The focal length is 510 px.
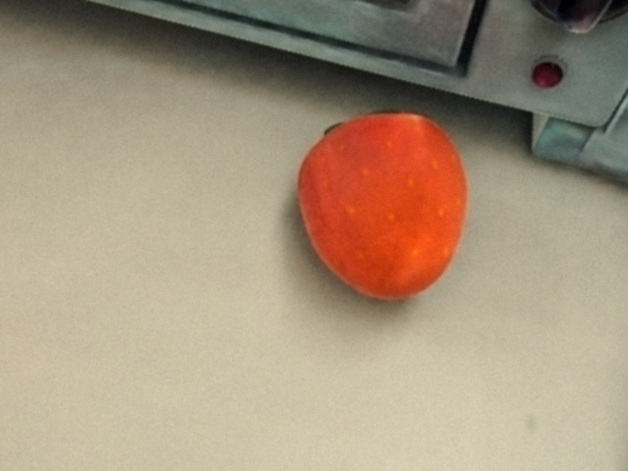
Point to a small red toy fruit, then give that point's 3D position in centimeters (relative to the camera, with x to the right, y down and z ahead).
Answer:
(391, 248), at (2.1, 0.1, 12.6)

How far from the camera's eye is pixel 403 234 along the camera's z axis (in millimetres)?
126

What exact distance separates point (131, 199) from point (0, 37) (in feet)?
0.368

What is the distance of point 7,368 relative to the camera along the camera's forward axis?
15.6cm

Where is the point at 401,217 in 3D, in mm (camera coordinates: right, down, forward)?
(24, -7, 126)

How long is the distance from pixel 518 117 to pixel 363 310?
117 mm

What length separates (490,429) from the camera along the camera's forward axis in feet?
0.474

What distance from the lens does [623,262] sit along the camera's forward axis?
170mm

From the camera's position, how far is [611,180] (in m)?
0.191

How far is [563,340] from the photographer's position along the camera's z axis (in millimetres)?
156

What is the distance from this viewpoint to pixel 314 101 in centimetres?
21.3

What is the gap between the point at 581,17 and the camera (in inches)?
4.62

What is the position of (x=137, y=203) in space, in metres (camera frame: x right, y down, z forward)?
(-0.054, -0.016, 0.184)
